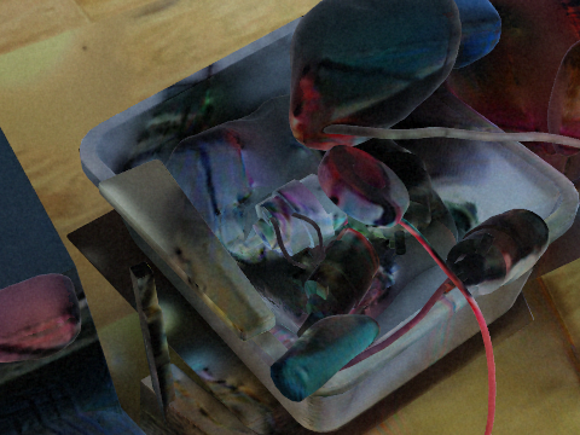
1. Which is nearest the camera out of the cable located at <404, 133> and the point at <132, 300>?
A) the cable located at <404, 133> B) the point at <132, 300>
A) the cable located at <404, 133>
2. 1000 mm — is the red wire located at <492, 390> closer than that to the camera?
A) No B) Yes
B) Yes
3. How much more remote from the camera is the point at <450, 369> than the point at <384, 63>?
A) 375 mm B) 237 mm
B) 237 mm
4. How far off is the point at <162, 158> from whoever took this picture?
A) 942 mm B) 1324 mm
A) 942 mm
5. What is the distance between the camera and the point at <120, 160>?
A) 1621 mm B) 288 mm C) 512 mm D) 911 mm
D) 911 mm
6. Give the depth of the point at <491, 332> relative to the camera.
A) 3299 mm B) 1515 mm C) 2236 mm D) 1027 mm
D) 1027 mm
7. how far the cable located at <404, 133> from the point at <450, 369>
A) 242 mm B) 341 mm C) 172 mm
B) 341 mm
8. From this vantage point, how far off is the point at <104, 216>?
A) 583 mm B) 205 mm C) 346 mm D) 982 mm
D) 982 mm
